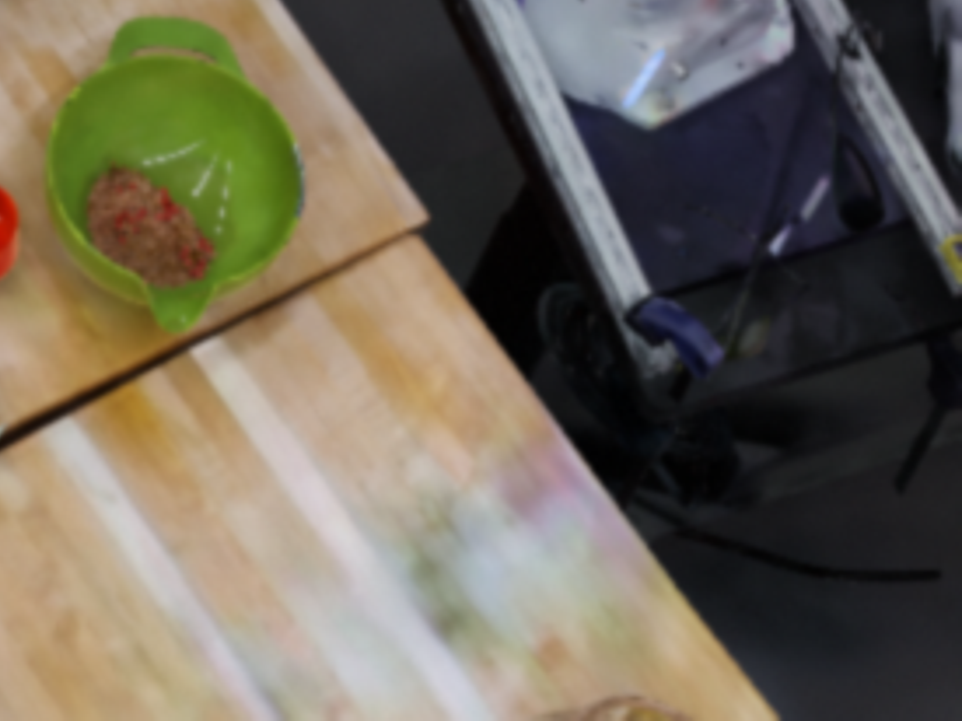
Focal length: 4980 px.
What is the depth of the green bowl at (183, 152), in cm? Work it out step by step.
Real span ≈ 19.2 cm
Edges: (80, 80), (268, 269)
Span in the image = sqrt((268 - 80)^2 + (269 - 80)^2) = 267 px
Depth = focal length * real span / span in the image = 4980 * 19.2 / 267 = 358.1 cm
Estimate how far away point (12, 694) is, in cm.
337.8
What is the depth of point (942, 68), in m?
3.944
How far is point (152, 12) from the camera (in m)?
3.673
